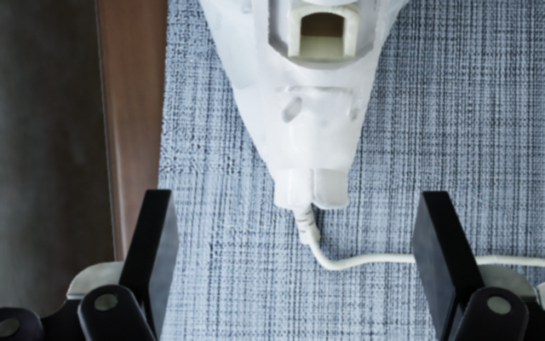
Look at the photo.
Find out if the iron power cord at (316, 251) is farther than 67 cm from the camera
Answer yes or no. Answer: no
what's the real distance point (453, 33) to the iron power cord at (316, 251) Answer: 16.1 cm
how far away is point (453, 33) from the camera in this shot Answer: 36.3 cm
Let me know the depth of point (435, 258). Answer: 14.4 cm
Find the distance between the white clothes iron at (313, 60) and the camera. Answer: 17.2 cm
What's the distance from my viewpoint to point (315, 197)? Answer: 19.6 cm
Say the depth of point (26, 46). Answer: 44.4 cm
